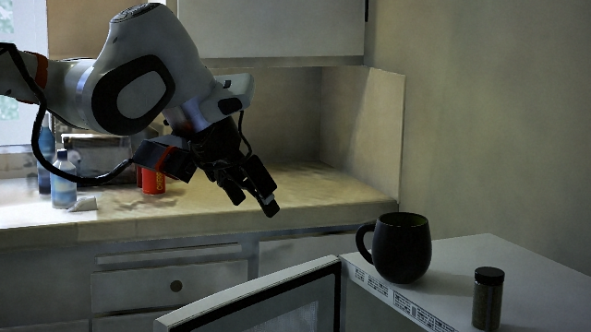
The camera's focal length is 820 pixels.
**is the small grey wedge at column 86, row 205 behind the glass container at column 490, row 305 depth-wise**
Yes

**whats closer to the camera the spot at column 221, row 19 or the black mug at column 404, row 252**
Looking at the spot at column 221, row 19 and the black mug at column 404, row 252, the camera sits closer to the black mug at column 404, row 252.

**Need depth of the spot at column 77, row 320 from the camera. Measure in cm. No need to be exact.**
As far as I can tell, the spot at column 77, row 320 is 217 cm from the camera.

